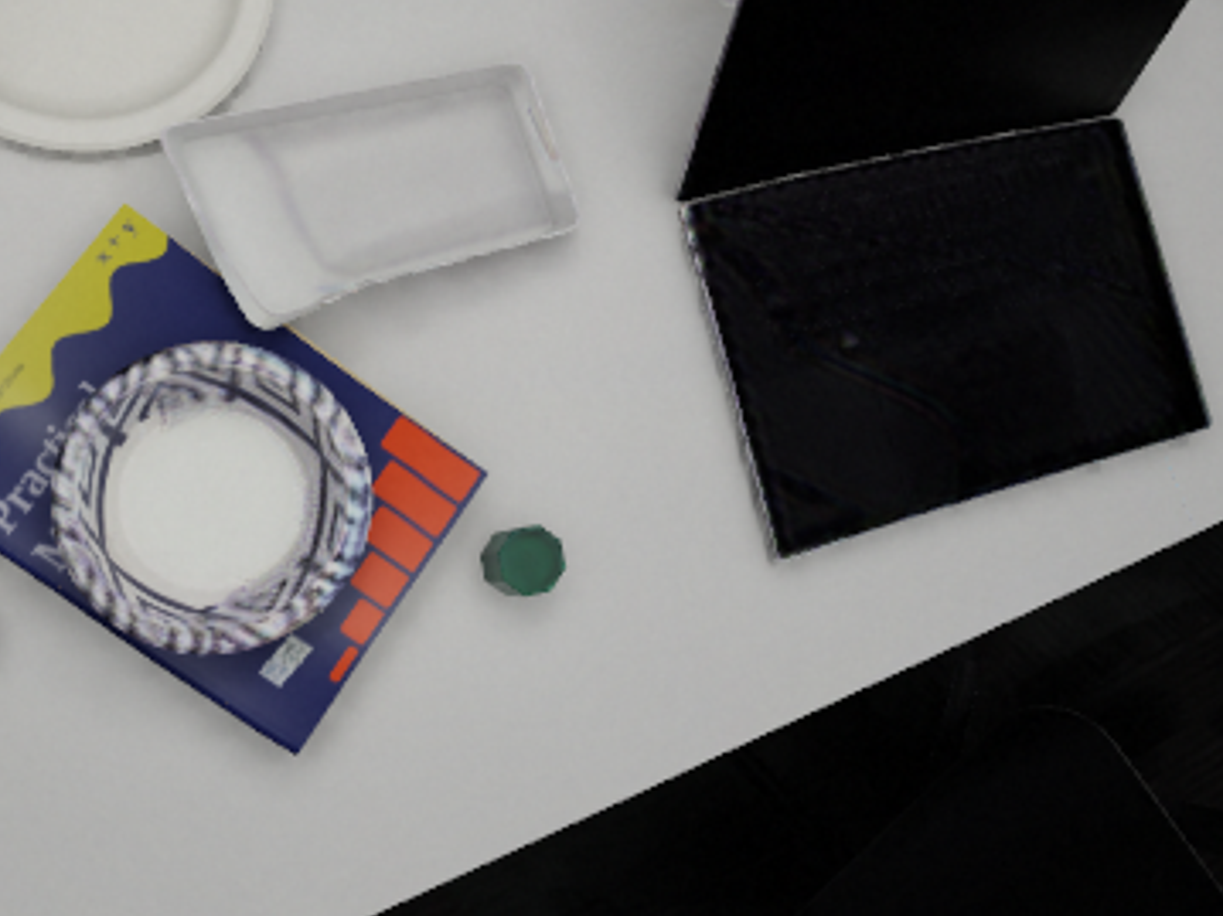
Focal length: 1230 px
> I'm trying to figure out if the laptop at <846, 389> or the patterned bowl at <168, 464> is closer to the camera. Which?
(1) the patterned bowl
(2) the laptop
1
> Set the gripper width for the patterned bowl at <168, 464>: how wide is it?
(1) 10.6 centimetres
(2) 15.2 centimetres
2
> What's the 3D distance the laptop at <846, 389> to the patterned bowl at <168, 464>?
(1) 382.9 centimetres
(2) 183.3 centimetres
(3) 42.0 centimetres
(4) 87.8 centimetres
3
